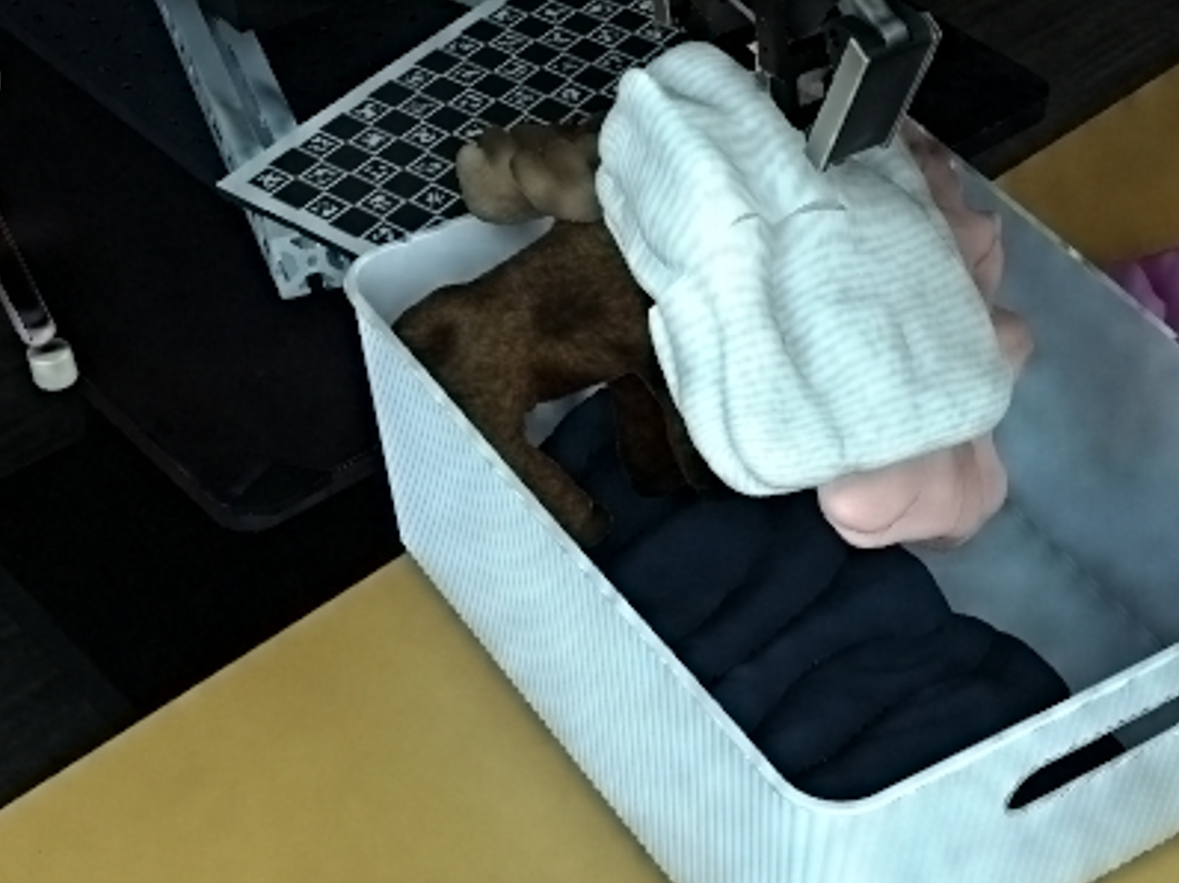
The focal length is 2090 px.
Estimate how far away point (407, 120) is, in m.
1.154
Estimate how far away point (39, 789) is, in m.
0.929
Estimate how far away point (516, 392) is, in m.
0.914
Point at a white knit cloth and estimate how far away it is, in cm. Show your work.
Position in the image: (830, 265)
Endpoints: (696, 41), (879, 467)
Apparent size = sqrt((879 - 696)^2 + (467 - 41)^2) = 464 px
Real size: about 15.9 cm
Depth = focal length * real size / apparent size = 2090 * 15.9 / 464 = 71.6 cm
